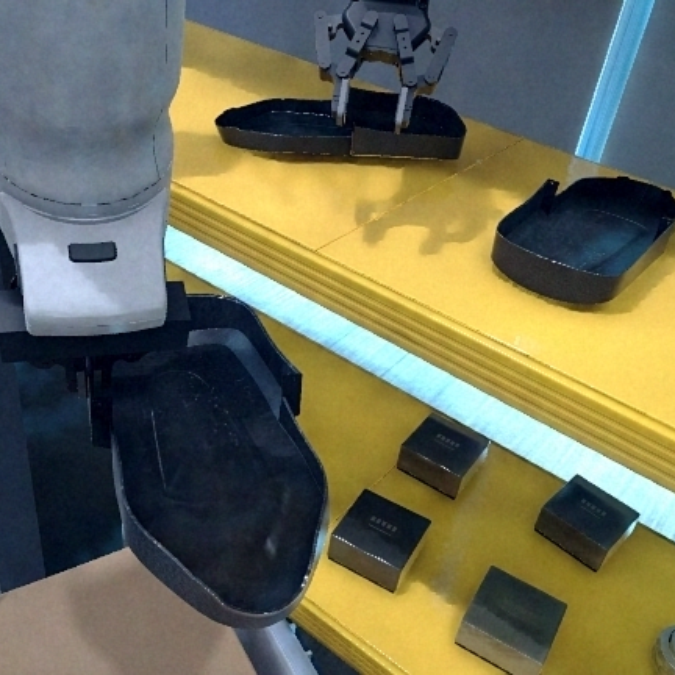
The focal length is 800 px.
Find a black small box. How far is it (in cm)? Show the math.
Position in the image: (582, 535)
Edges: (564, 551), (606, 491)
Size in the image = √((606 − 564)² + (551 − 491)²) = 73 px
Real size ≈ 12.0 cm
Depth = focal length × real size ÷ size in the image = 800 × 12.0 ÷ 73 = 131.5 cm
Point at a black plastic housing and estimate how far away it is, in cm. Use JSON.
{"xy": [200, 414], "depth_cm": 58.8}
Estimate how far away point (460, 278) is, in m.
0.811
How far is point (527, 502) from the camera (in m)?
1.315
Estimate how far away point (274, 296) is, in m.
2.144
